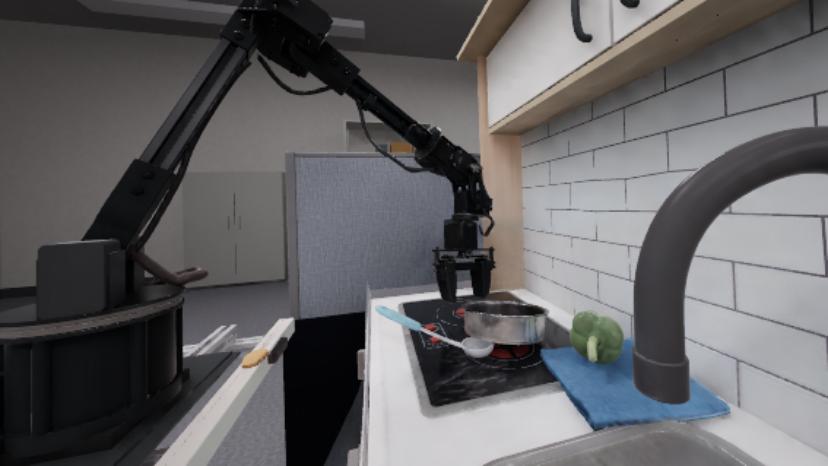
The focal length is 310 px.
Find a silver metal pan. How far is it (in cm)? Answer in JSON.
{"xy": [501, 327], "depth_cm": 30.7}
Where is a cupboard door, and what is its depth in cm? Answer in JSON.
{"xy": [584, 32], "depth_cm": 29.7}
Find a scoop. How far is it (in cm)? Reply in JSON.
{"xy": [478, 351], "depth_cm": 30.0}
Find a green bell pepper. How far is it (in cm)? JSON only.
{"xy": [603, 333], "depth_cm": 27.5}
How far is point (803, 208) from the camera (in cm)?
19.6
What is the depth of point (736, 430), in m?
0.213
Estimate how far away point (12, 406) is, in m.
0.196
